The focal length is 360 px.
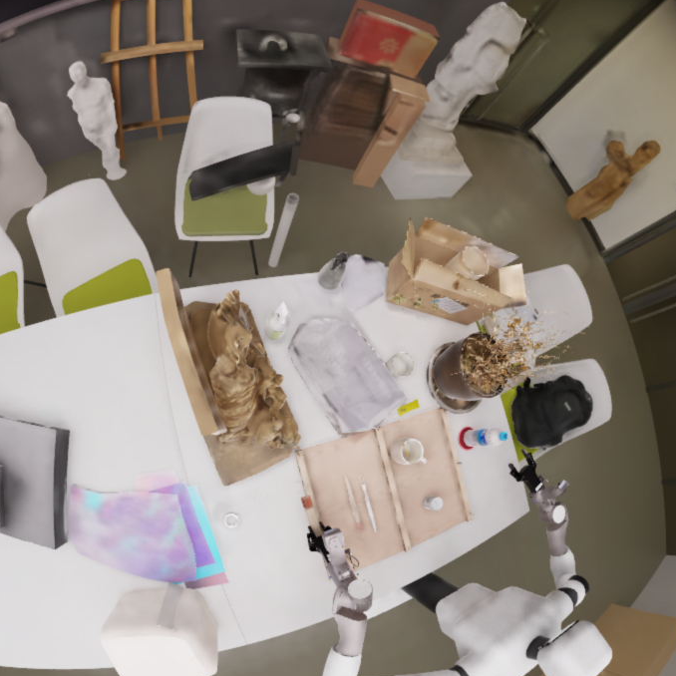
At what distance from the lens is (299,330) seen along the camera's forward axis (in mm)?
1155

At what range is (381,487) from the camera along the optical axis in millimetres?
1106

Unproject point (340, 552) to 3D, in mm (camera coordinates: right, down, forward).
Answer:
(3, 518, 754)

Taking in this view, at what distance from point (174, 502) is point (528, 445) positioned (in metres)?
1.608

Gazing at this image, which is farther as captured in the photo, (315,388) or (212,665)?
(315,388)

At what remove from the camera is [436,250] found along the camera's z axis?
3.999 ft

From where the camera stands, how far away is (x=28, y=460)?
28.19 inches

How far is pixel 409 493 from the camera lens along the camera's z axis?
1.127 metres

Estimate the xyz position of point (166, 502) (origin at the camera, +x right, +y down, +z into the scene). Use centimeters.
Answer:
(-51.2, 48.1, 89.5)

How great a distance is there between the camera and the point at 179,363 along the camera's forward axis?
696 millimetres

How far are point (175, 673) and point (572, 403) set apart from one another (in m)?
1.978

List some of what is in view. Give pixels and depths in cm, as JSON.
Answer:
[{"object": "plant pot", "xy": [464, 368], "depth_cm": 110.4}, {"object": "golden-brown sculpted model", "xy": [251, 390], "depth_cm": 90.8}, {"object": "purple iridescent sheet", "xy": [169, 551], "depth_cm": 85.1}]

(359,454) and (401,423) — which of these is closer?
(359,454)

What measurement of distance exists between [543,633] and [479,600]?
0.254 meters

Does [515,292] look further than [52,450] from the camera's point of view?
Yes

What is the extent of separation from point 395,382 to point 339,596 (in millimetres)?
713

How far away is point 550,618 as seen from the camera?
60.6 cm

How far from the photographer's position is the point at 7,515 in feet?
2.094
